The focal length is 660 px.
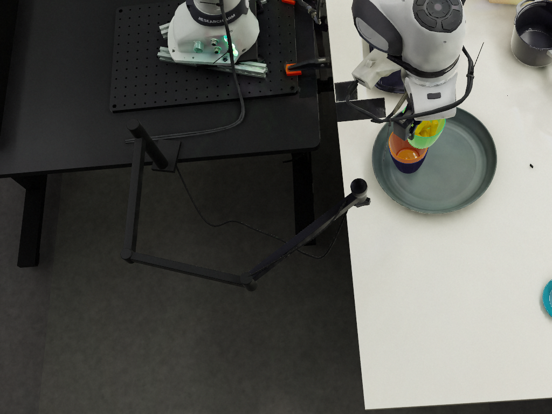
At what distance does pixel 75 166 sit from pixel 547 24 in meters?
1.11

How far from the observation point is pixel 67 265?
2304 mm

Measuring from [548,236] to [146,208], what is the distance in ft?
4.70

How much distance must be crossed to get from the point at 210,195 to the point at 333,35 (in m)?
0.92

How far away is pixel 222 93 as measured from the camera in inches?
61.87

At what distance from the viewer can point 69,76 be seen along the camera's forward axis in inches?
65.61

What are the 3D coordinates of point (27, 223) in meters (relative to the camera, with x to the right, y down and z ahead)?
(-0.856, 0.057, 2.292)

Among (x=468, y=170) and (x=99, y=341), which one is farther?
(x=99, y=341)

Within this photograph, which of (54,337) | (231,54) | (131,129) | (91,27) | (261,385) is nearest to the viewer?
(131,129)

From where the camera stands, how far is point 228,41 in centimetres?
146.0

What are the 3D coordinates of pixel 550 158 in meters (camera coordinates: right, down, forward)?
(0.562, -0.099, 1.362)

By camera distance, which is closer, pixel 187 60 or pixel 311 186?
pixel 187 60

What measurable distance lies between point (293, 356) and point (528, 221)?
97.8 cm

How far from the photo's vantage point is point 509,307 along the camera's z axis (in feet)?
4.16

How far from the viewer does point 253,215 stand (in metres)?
2.27

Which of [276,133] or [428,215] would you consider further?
[276,133]

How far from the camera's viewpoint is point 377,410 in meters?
1.98

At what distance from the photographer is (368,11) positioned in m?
0.97

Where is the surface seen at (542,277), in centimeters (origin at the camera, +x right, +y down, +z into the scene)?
(51.3, 13.5, 128.0)

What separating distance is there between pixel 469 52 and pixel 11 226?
5.616 feet

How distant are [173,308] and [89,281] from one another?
12.57 inches

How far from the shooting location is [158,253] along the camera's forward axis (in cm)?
226.9

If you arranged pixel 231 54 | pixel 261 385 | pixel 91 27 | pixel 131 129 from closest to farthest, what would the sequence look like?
pixel 131 129 < pixel 231 54 < pixel 91 27 < pixel 261 385
